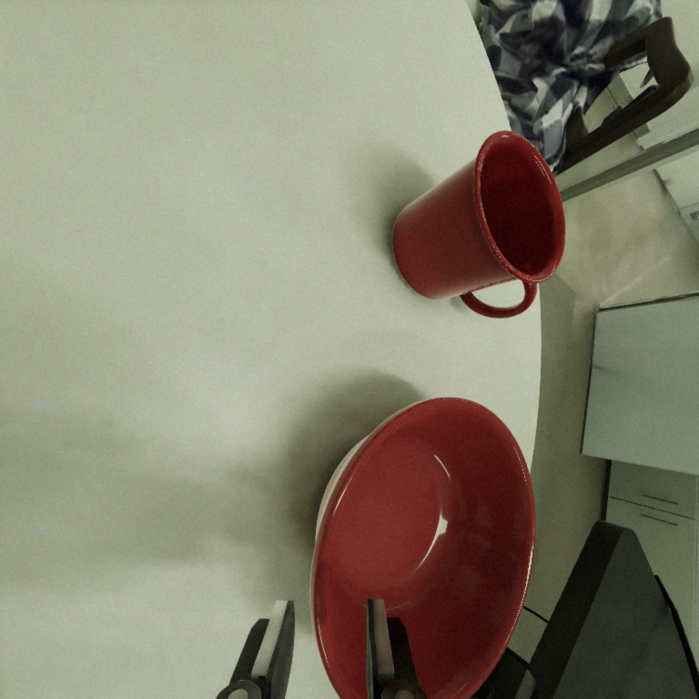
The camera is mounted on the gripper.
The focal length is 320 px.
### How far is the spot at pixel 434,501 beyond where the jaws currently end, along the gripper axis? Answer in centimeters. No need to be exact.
11 cm

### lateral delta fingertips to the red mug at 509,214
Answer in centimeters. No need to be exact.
right by 13 cm

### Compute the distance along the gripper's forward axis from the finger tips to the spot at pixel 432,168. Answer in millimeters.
115 mm

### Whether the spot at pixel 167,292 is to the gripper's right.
no

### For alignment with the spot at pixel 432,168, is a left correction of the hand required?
no

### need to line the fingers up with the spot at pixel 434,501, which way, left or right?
right

